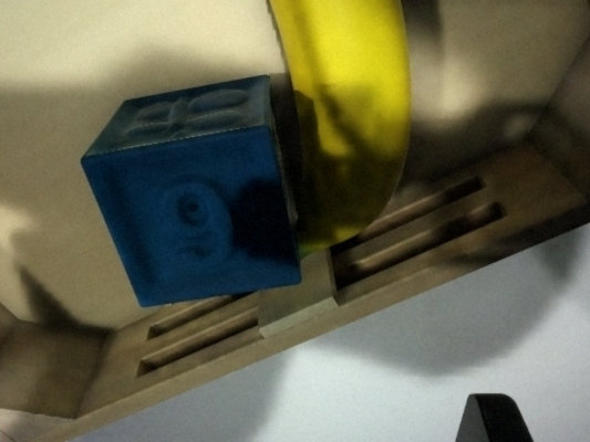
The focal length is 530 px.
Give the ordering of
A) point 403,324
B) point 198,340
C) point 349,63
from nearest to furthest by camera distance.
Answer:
point 349,63 < point 198,340 < point 403,324

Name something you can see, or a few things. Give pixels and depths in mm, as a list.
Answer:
- blue block (180, 192): 153 mm
- yellow banana (350, 158): 166 mm

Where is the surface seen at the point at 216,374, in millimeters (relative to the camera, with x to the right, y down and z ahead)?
(-29, 57, 198)

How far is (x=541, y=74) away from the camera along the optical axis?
19.3cm

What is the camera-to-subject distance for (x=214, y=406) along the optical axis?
0.284 metres

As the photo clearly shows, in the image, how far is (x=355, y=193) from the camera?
17.3 centimetres

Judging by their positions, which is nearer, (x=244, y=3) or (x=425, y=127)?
(x=244, y=3)

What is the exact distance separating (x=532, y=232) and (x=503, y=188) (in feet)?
0.081

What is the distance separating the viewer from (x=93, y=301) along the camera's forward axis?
23.9 centimetres

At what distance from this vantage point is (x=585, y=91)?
0.180m

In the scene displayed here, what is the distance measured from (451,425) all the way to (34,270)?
23.2cm

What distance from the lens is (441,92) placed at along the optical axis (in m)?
0.194

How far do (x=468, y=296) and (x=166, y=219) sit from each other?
0.156 meters

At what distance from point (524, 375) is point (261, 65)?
21.0cm

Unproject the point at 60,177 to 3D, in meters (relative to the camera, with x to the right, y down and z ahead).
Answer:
(-0.092, -0.017, 0.206)

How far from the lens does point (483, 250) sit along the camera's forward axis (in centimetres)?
17.3

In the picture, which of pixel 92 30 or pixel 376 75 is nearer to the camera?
pixel 376 75

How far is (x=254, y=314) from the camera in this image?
20.8 centimetres
